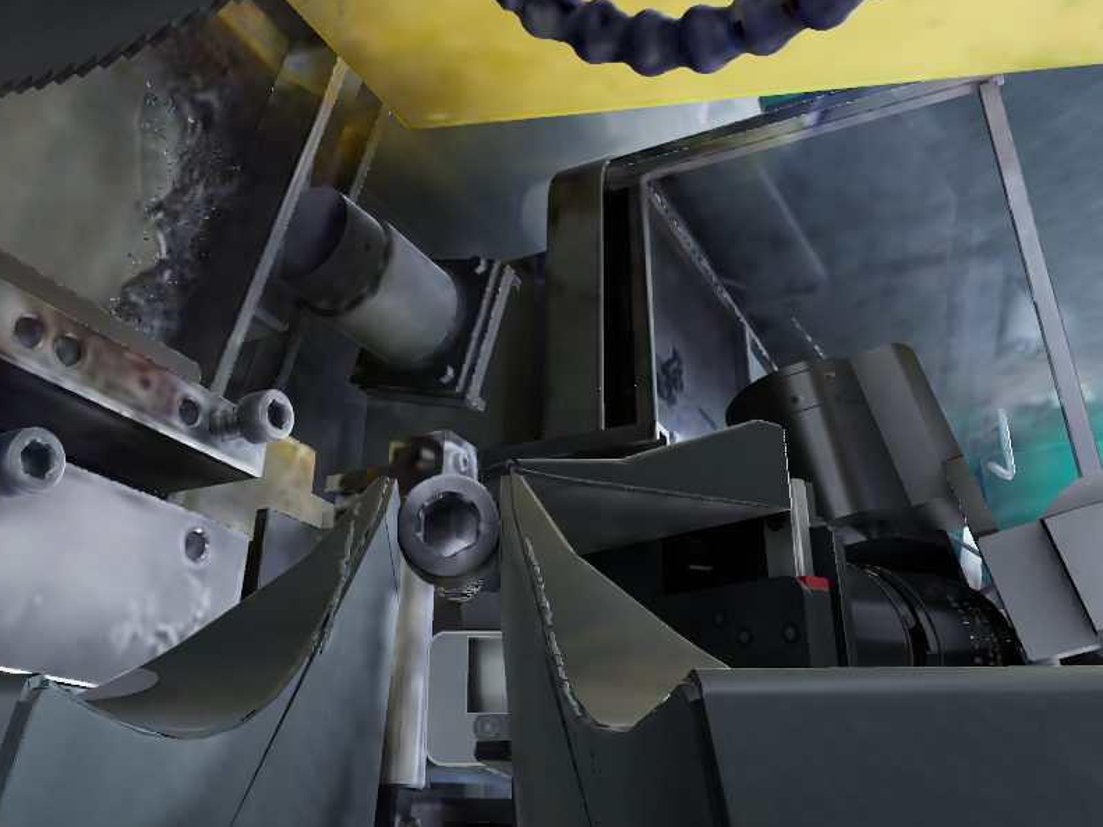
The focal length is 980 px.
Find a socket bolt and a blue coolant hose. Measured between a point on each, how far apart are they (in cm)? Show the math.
Socket bolt: pixel (451, 552), depth ≈ 15.0 cm
Blue coolant hose: pixel (610, 36), depth ≈ 23.5 cm
Gap across the image ≈ 11.1 cm
Depth gap = 23.5 − 15.0 = 8.5 cm
Straight-line distance = √(gap across the image² + depth gap²) = √(11.1² + 8.5²) = 14.0 cm
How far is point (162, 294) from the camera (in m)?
0.738
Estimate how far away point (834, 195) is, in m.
1.855
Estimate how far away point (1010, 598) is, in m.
0.267
